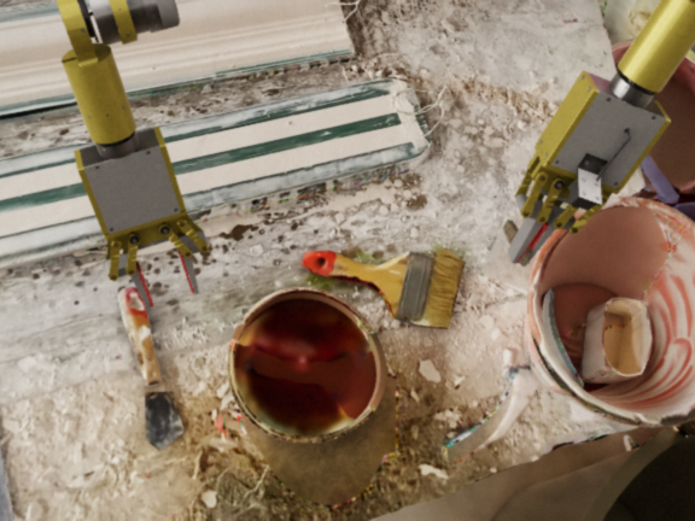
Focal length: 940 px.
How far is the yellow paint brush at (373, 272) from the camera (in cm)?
122.1
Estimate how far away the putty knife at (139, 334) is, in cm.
115.6
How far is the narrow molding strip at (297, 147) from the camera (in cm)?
130.3
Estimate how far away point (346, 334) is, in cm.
119.4
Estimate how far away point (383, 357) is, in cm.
117.2
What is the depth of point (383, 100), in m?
1.296
